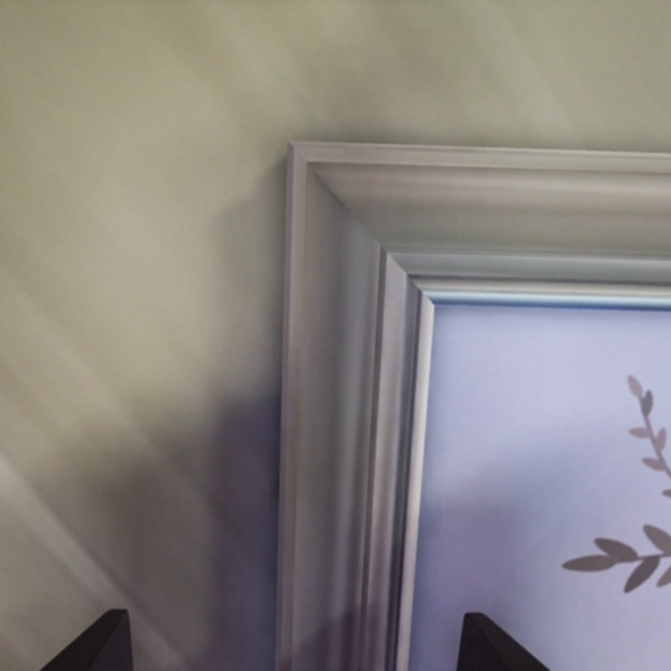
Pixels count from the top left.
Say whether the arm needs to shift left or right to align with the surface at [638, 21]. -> Going by the photo, right.
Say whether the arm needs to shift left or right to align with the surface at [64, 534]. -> Going by the photo, left.
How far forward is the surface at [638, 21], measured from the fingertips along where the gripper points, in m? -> Around 0.046 meters forward.
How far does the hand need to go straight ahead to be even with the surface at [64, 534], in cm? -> Around 3.3 centimeters to go.
